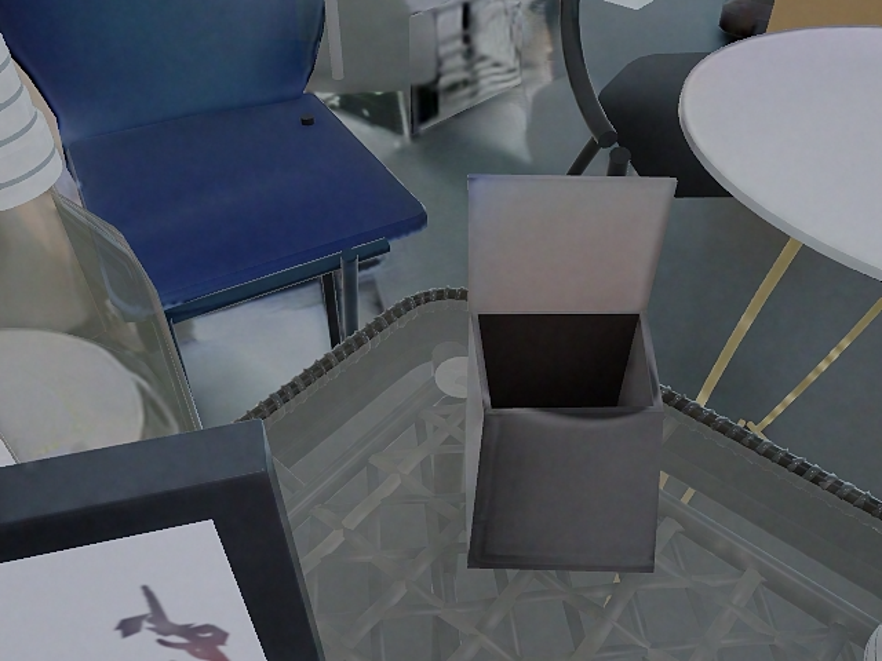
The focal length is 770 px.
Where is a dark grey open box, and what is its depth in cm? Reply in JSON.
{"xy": [536, 325], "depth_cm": 33.9}
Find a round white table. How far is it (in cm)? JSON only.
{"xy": [822, 116], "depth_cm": 66.2}
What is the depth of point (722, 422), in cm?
41.1
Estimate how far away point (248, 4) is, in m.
1.026
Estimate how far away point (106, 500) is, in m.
0.147
